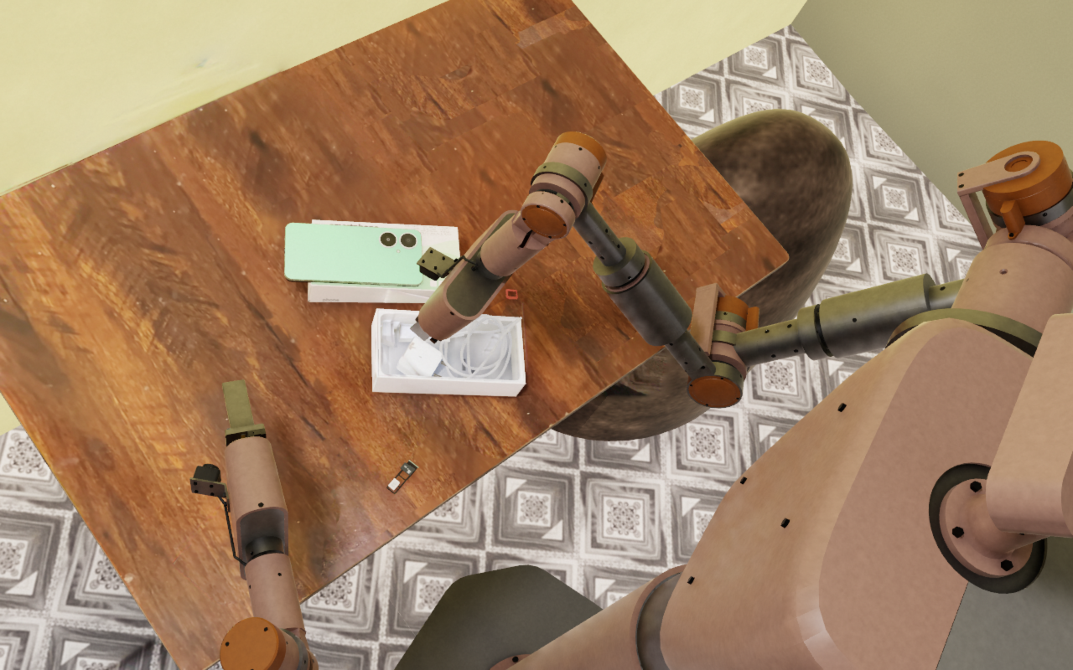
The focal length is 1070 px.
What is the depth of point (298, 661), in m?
0.94
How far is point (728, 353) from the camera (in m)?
1.21
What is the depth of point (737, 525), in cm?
89.9
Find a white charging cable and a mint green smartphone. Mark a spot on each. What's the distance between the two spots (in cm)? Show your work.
White charging cable: pixel (486, 320), depth ≈ 133.6 cm
Mint green smartphone: pixel (364, 262), depth ≈ 132.4 cm
Offset across the image ≈ 16.6 cm
Depth offset = 133.6 - 132.4 = 1.2 cm
Distance = √(offset across the image² + depth offset²) = √(16.6² + 1.2²) = 16.6 cm
